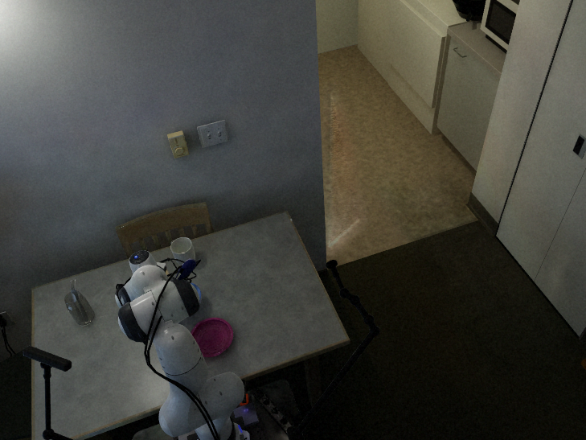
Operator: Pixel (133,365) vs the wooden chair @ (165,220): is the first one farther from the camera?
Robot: No.
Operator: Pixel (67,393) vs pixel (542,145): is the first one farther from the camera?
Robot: No.
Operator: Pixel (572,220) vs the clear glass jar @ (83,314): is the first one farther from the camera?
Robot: Yes.
